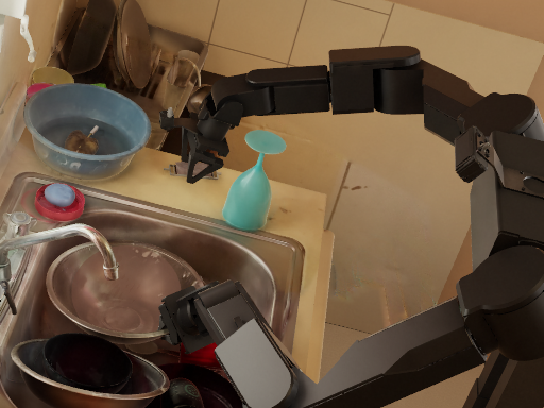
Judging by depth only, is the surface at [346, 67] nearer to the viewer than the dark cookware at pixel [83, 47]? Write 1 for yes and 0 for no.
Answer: 1
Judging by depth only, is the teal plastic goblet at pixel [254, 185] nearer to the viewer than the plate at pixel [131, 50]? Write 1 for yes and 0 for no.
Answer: 1
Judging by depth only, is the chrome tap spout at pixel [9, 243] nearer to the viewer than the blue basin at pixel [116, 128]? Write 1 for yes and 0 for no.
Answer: 1
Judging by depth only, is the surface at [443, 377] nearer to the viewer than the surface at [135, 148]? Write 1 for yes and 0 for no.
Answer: 1
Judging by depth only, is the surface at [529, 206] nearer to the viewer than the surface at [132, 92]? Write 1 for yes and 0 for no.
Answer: 1
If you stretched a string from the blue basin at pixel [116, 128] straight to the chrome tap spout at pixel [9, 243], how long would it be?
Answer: Roughly 52cm.
